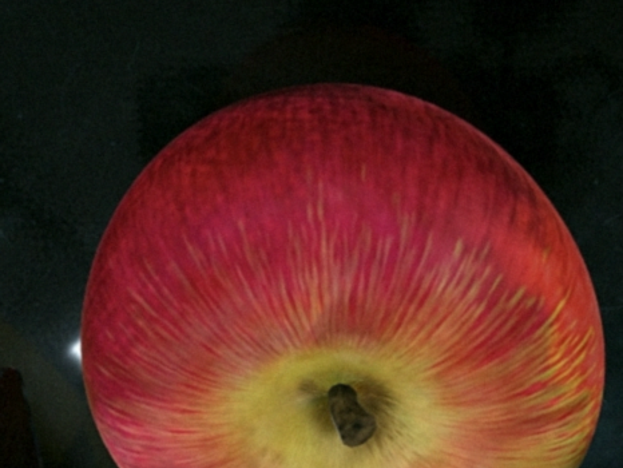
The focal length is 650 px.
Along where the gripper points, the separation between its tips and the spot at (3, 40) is 1.7 inches.
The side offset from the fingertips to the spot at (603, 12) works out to 1.9 inches to the right.
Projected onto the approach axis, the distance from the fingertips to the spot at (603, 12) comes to 1.7 inches.
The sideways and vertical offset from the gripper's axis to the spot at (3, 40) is 2.5 inches to the left and 1.7 inches up.
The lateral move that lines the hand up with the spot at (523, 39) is 1.3 inches to the right.
